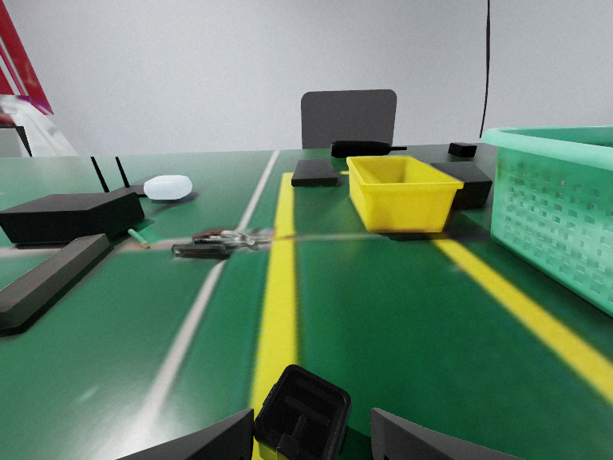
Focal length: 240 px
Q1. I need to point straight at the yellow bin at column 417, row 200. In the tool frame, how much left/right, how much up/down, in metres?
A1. right 0.111 m, up 0.121 m

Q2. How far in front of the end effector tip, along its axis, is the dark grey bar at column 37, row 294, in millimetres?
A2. 81 mm

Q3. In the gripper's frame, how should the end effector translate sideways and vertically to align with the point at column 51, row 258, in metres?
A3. left 0.220 m, up 0.062 m

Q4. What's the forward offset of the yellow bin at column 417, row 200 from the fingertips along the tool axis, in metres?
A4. 0.146 m

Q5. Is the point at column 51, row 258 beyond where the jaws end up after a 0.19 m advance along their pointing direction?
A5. no

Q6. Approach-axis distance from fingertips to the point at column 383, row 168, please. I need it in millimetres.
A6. 254 mm

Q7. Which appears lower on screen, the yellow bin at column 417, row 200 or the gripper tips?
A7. the gripper tips

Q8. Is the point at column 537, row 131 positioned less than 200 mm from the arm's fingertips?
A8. no

